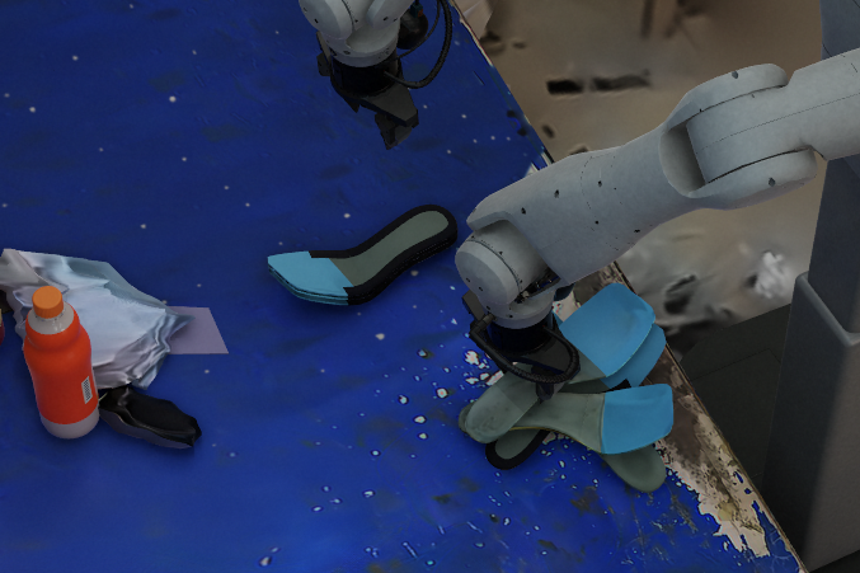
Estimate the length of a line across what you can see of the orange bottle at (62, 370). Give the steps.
Actual size ~ 6.4 cm
Edges: (31, 377), (92, 365)
Apparent size = sqrt((92 - 31)**2 + (377 - 365)**2) = 62 px
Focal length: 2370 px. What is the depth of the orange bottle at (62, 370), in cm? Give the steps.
Distance = focal length * actual size / apparent size = 2370 * 6.4 / 62 = 244.6 cm
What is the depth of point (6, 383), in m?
2.595
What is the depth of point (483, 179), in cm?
279.5
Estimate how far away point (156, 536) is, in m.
2.472
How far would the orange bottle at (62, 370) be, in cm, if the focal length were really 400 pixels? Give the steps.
Distance = focal length * actual size / apparent size = 400 * 6.4 / 62 = 41.3 cm
